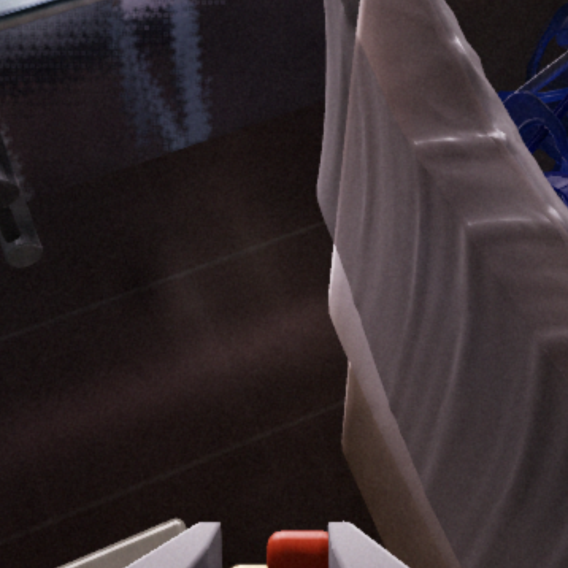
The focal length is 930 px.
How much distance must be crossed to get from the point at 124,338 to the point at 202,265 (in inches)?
6.71

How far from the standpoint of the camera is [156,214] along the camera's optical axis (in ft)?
4.971

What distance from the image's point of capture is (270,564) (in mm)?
112

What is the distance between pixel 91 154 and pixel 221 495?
69.6cm

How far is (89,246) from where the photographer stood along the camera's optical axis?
1483mm

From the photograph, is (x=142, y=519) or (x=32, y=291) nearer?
(x=142, y=519)

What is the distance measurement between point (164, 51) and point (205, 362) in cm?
78.9

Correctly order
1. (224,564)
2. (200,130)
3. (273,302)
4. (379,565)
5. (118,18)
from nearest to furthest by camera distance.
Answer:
(379,565) → (118,18) → (200,130) → (224,564) → (273,302)

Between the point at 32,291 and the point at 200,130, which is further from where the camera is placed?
the point at 32,291

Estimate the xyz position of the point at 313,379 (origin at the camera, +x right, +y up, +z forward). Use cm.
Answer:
(4.3, -13.9, 134.7)

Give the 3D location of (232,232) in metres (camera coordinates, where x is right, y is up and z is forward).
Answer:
(-0.083, 0.083, 1.494)

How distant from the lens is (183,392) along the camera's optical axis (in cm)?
134.0

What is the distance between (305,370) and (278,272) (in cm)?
17.8

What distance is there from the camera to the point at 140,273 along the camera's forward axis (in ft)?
4.768

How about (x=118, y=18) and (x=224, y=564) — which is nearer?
(x=118, y=18)

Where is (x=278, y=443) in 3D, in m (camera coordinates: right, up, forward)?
(-0.008, -0.222, 1.294)

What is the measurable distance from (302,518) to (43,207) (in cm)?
67.2

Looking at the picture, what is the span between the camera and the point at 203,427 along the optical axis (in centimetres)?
130.9

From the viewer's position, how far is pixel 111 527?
1234 millimetres

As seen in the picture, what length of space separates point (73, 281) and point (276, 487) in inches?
18.21

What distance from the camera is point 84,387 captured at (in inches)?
53.02

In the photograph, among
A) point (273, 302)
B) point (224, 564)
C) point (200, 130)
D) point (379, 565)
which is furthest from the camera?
point (273, 302)

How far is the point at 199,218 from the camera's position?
4.955 feet
